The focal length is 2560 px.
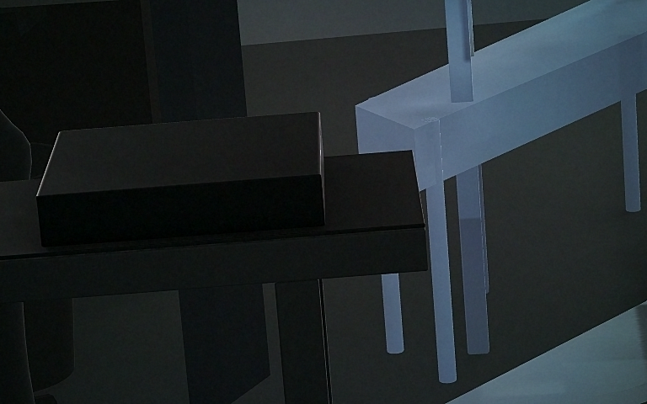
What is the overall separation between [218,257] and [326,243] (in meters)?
0.098

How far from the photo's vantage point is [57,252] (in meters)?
2.318

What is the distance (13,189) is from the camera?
2526 millimetres

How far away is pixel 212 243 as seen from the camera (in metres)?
2.317

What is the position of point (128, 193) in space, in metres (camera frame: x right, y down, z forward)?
(-0.177, -0.008, 2.320)

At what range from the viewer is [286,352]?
92.23 inches

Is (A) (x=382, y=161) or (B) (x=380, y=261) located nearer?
(B) (x=380, y=261)

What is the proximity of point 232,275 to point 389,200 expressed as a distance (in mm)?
174

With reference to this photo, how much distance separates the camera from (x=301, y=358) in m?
2.345

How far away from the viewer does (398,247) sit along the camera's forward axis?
7.595 feet

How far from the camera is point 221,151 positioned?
7.940ft

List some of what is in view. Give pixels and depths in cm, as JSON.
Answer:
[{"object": "black box", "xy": [135, 173], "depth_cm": 236.8}]

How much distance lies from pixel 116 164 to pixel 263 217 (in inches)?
6.53

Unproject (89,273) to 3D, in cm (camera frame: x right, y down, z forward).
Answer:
(-21.2, 6.5, 231.9)

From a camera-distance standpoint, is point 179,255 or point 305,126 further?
point 305,126

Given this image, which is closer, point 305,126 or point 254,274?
point 254,274

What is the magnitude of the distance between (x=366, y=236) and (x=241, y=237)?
0.113 meters

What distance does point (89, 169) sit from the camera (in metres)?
2.394
